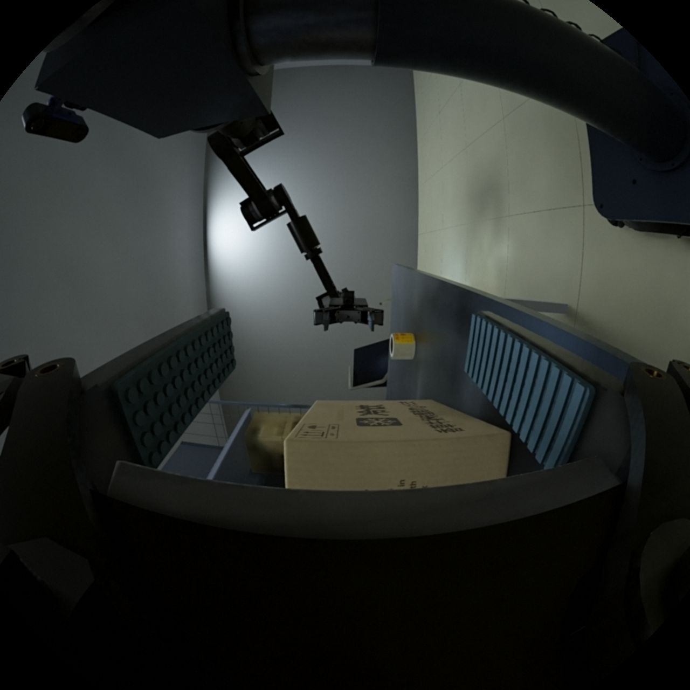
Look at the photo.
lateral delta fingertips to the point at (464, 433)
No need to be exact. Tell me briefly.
For the point at (464, 433): 11 cm to the right.
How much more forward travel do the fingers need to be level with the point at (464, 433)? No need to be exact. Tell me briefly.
Still 10 cm.
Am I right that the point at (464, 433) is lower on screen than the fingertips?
Yes.
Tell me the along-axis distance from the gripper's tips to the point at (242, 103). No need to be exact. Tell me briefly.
The point at (242, 103): 31 cm.
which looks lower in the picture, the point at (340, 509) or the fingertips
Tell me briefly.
In the picture, the point at (340, 509) appears lower than the fingertips.
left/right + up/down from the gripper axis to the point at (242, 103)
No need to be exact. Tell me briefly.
It's 16 cm to the left and 28 cm up.
